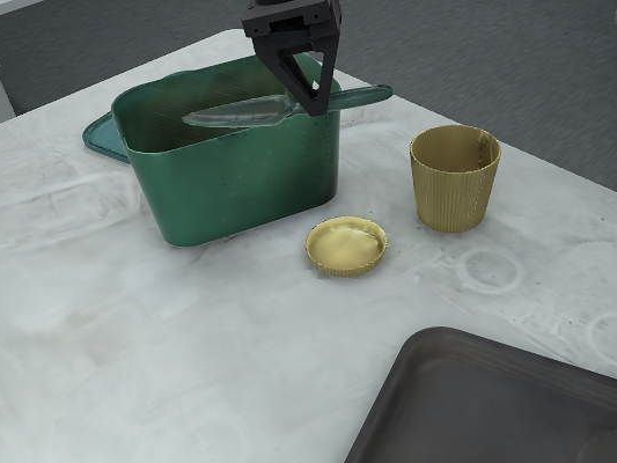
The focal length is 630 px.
<question>How far is the gold pot saucer at (349, 240) from me, looking through this camera? Reply in plain English.</question>
<answer>The depth of the gold pot saucer at (349, 240) is 73.3 cm.</answer>
<question>Which object, the gold flower pot at (464, 154) or the green trowel at (221, 115), has more distance to the camera? Reply in plain English.</question>
<answer>Depth comparison of the gold flower pot at (464, 154) and the green trowel at (221, 115): the farther is the gold flower pot.</answer>
<question>Between the gold pot saucer at (349, 240) and the green trowel at (221, 115), how far is it? Reply in plain English.</question>
<answer>The gold pot saucer at (349, 240) lies at a distance from the green trowel at (221, 115) of about 23.5 cm.</answer>
<question>Tell me which of the surface at (6, 239) and the surface at (94, 117) is more distant from the lens. Reply in plain English.</question>
<answer>Of the surface at (6, 239) and the surface at (94, 117), the one farther from the camera is the surface at (94, 117).</answer>
<question>is the surface at (257, 139) further away than 150 cm from cam
(yes/no)</question>
<answer>no</answer>
